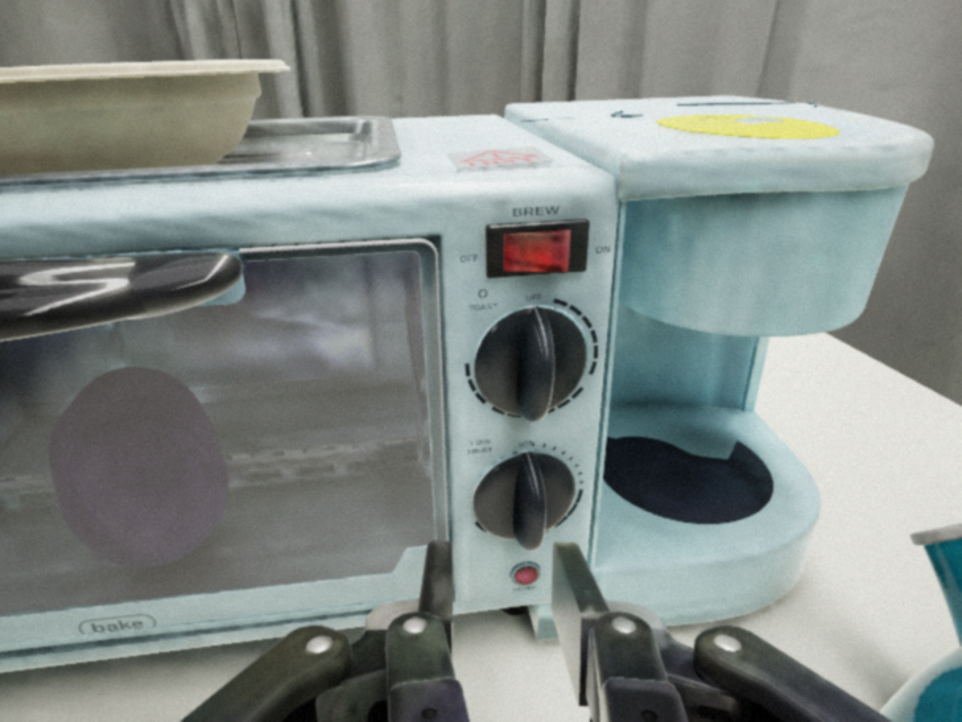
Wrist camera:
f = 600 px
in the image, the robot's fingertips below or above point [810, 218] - Below.
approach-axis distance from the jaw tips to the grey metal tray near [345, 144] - 15 centimetres.
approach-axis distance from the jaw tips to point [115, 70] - 2 centimetres.
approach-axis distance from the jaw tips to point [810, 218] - 4 centimetres.
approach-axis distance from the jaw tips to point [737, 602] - 9 centimetres.
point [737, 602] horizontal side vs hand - Right.
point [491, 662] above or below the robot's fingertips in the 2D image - Below.
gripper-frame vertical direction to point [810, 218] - Up.
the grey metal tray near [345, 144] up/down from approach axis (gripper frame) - 14 centimetres up.
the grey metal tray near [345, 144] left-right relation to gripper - Left.
